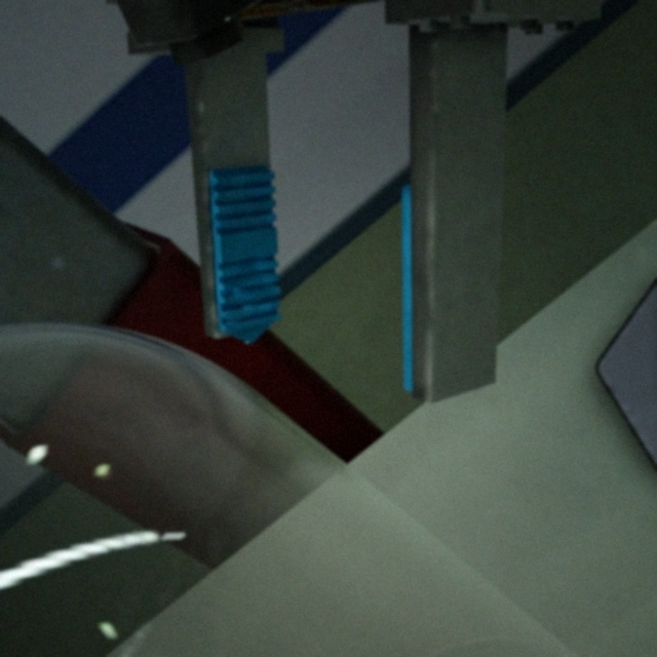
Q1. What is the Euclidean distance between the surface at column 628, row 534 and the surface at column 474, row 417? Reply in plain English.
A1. That's roughly 3.9 inches.

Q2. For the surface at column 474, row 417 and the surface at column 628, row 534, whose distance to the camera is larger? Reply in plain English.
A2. It's the surface at column 474, row 417.

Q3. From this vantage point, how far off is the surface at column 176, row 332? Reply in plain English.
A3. Somewhere near 20.0 inches.

